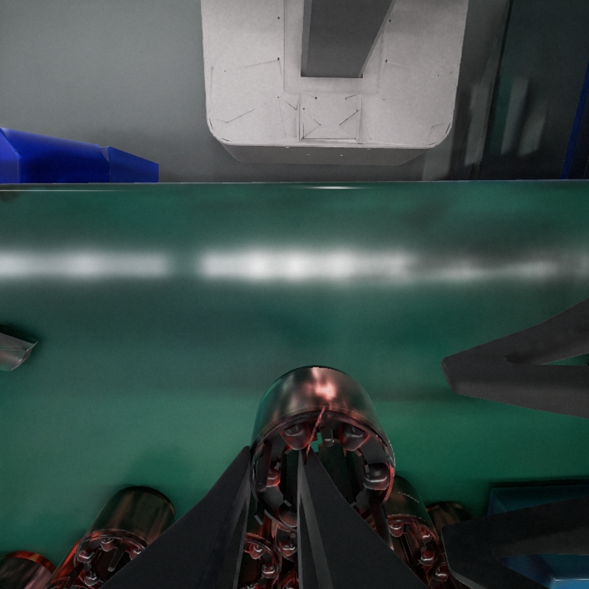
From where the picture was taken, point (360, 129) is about 59.6 centimetres away.
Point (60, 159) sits 52.1 centimetres from the camera.
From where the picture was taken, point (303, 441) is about 8.9 centimetres away.
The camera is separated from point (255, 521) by 17.6 centimetres.
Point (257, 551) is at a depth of 16.6 centimetres.
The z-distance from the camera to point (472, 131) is 78.0 centimetres.
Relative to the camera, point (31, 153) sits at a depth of 47.0 centimetres.
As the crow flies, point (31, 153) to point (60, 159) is 5.3 centimetres.
